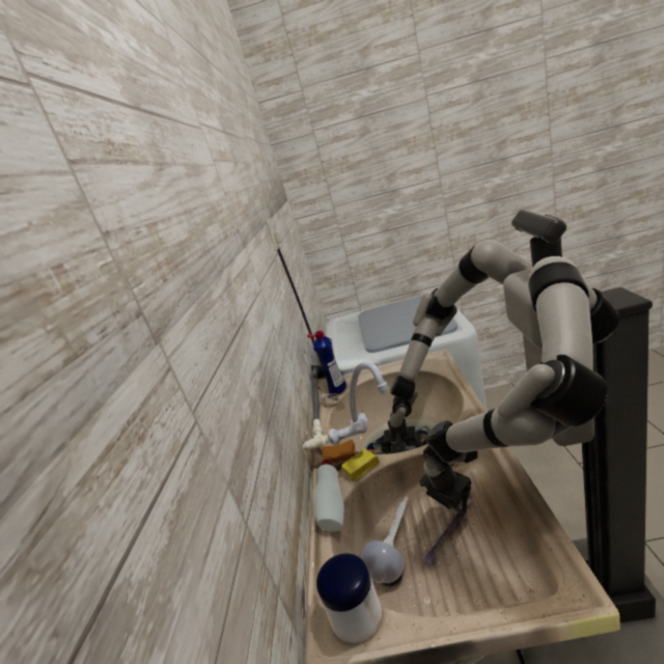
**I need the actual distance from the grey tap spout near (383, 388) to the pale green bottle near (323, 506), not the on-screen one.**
12.4 in

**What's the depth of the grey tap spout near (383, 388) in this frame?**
36.4 in

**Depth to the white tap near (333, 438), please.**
43.1 in

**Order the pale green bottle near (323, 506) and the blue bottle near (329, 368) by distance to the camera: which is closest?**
The pale green bottle

